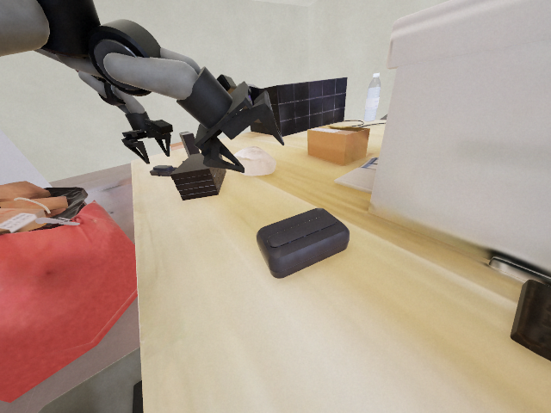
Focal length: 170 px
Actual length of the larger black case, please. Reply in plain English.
around 11.3 centimeters
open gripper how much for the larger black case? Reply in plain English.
About 7.2 centimeters.
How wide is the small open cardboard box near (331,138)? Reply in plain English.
18.3 centimeters, roughly.
